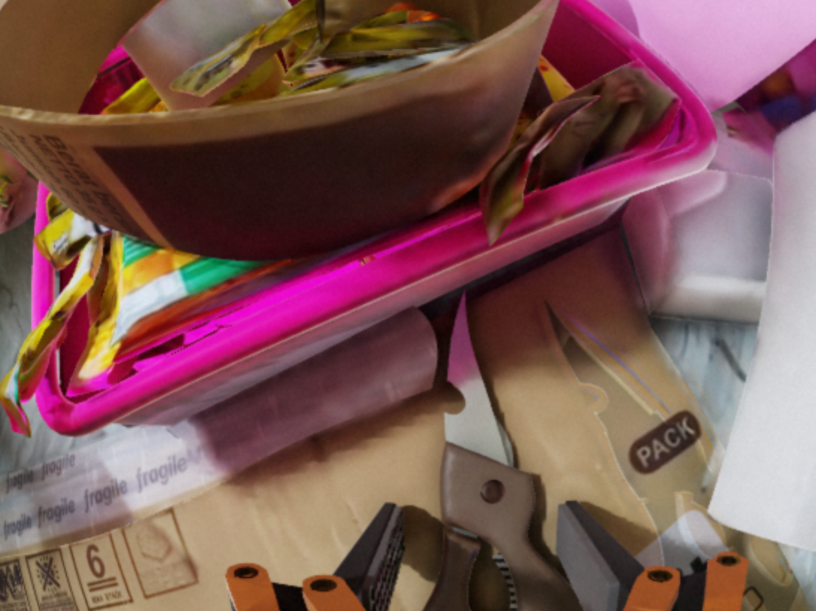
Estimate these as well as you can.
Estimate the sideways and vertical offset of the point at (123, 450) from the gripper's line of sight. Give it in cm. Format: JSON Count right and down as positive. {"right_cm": -16.7, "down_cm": -1.4}
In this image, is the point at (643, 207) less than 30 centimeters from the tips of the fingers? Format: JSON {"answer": true}
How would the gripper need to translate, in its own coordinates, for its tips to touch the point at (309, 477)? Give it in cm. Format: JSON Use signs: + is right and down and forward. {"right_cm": -6.8, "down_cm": -1.5, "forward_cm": 0.7}
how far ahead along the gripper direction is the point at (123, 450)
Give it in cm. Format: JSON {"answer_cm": 0.6}
